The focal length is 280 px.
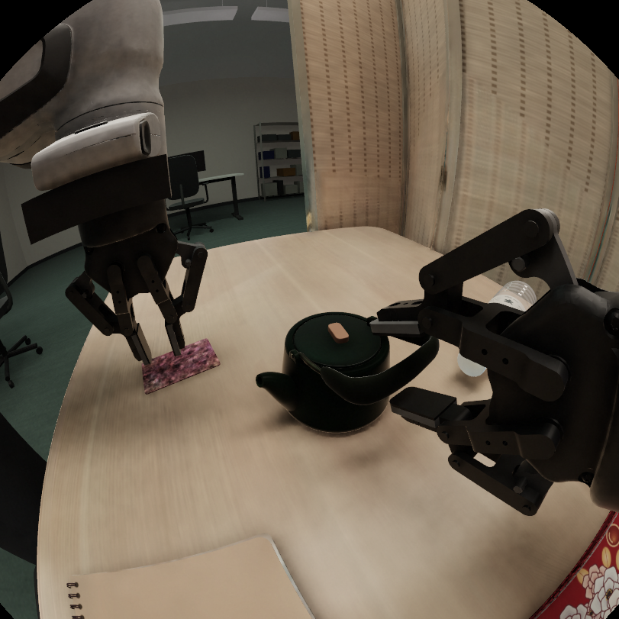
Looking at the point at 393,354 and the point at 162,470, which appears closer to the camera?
the point at 162,470

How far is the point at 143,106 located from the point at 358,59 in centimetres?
79.1

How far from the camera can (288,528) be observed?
0.134 metres

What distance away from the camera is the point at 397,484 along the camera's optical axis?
0.157 meters

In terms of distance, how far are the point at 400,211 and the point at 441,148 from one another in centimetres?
49.2

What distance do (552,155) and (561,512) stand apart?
689mm

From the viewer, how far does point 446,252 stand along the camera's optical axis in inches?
22.93

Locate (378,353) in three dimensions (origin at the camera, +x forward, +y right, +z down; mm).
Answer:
(194, 49, 31)

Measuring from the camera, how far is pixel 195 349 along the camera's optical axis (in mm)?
292

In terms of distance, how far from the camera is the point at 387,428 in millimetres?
200

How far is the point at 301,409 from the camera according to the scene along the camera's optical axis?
19.7 centimetres

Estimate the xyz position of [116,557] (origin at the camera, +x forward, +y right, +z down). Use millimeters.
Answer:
(98, -131, 158)

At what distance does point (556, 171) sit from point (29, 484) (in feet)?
3.705

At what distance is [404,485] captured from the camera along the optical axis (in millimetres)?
155

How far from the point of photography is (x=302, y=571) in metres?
0.109

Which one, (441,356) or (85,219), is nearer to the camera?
(85,219)

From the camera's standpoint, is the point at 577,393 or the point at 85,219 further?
the point at 85,219
